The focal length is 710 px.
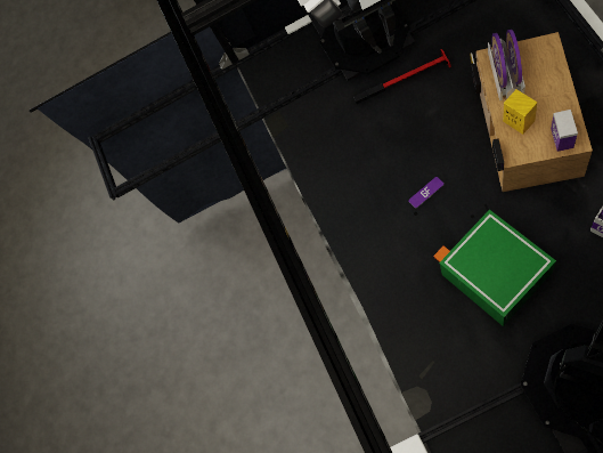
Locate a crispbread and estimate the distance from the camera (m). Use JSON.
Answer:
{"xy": [512, 42], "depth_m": 1.396}

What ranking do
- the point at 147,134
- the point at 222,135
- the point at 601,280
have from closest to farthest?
1. the point at 222,135
2. the point at 601,280
3. the point at 147,134

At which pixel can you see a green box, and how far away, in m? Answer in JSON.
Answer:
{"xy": [499, 255], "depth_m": 1.400}

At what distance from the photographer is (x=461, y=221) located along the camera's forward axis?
1535mm

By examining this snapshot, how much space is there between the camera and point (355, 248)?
157.3cm

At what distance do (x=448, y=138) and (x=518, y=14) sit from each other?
35.3cm

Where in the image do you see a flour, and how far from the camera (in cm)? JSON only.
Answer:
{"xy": [515, 116], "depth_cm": 139.1}

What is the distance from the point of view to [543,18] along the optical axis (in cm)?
164.9

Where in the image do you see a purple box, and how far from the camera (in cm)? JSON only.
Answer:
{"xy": [567, 132], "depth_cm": 134.2}

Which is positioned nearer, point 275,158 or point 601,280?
point 601,280

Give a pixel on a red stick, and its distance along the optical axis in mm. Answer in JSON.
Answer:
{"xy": [364, 97], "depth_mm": 1676}

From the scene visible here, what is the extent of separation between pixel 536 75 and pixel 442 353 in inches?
23.72

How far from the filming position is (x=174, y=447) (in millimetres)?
2281

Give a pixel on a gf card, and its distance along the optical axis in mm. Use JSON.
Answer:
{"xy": [438, 185], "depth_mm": 1571}

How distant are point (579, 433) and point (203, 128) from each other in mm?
1290

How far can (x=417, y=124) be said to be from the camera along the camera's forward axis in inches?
64.42

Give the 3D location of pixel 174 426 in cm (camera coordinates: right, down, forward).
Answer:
(-41.2, 65.0, 230.5)

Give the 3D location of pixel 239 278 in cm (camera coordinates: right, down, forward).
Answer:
(-21.1, 17.9, 242.2)

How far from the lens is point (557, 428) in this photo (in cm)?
133.3

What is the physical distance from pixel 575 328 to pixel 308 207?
2.049 feet

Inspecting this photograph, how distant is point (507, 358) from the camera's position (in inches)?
55.82

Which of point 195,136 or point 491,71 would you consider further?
point 195,136

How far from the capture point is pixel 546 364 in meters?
1.37
